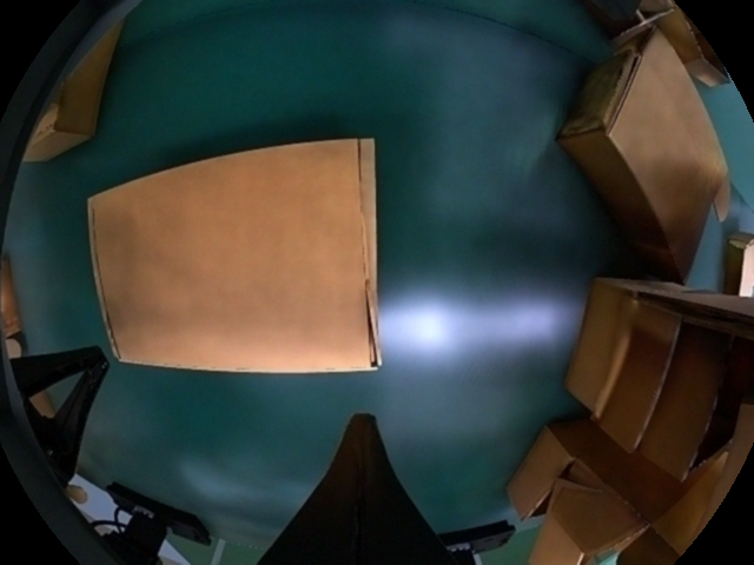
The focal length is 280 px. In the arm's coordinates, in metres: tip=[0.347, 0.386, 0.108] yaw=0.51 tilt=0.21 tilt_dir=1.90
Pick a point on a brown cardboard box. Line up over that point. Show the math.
Brown cardboard box: at (292, 226)
Spot straight below the gripper: (360, 362)
Gap right in the image ≈ -0.031 m
Gap up in the image ≈ 0.066 m
Image right, in the arm's axes = (cos(yaw), sin(yaw)) = (cos(0.51), sin(0.51)) = (0.873, 0.488)
Image up, in the arm's axes = (-sin(yaw), cos(yaw)) = (-0.488, 0.873)
Move = gap right × image right + gap up × image up = -0.031 × (0.873, 0.488) + 0.066 × (-0.488, 0.873) = (-0.059, 0.042) m
Target = tip + move = (0.347, 0.386) + (-0.059, 0.042) = (0.288, 0.428) m
Length of the move = √((-0.059)² + 0.042²) = 0.072 m
Lined up to begin with (within 0.02 m)? 0.072 ≥ 0.02, so no
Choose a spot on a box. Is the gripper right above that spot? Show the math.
Box: at (639, 372)
Spot straight below the gripper: (360, 362)
Gap right in the image ≈ 0.196 m
Gap up in the image ≈ -0.022 m
Image right, in the arm's axes = (cos(yaw), sin(yaw)) = (cos(0.51), sin(0.51)) = (0.873, 0.488)
Image up, in the arm's axes = (-sin(yaw), cos(yaw)) = (-0.488, 0.873)
Move = gap right × image right + gap up × image up = 0.196 × (0.873, 0.488) + (-0.022) × (-0.488, 0.873) = (0.182, 0.076) m
Target = tip + move = (0.347, 0.386) + (0.182, 0.076) = (0.529, 0.462) m
Length of the move = √(0.182² + 0.076²) = 0.197 m
Lined up (within 0.02 m)? 0.197 ≥ 0.02, so no
